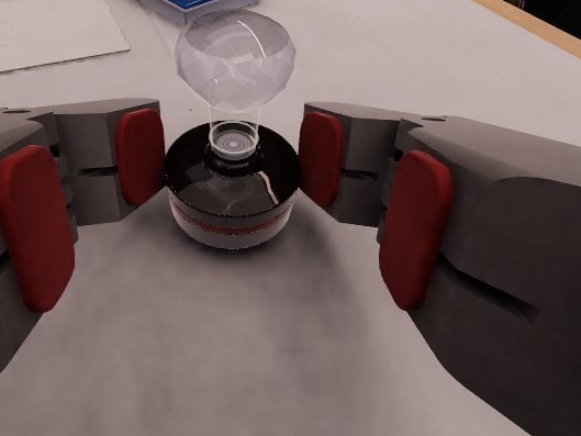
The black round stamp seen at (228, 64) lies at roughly 8.1 centimeters from the camera.
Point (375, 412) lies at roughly 11.6 centimeters from the camera.
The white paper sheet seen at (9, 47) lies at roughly 20.1 centimeters from the camera.
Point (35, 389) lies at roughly 9.8 centimeters from the camera.
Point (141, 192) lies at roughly 11.0 centimeters from the camera.
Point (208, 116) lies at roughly 19.2 centimeters from the camera.
